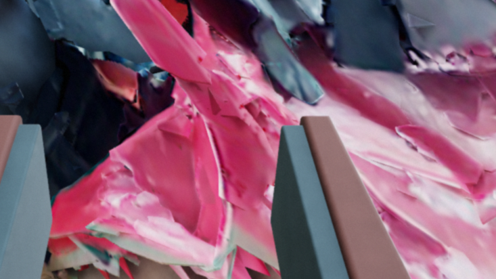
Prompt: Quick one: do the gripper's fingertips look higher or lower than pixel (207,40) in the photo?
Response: Lower.

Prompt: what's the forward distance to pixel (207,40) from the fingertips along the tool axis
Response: 0.194 m.

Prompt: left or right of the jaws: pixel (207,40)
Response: Right.

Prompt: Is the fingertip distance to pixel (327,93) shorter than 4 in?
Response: Nope.

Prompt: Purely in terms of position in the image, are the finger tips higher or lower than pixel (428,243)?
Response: Higher.

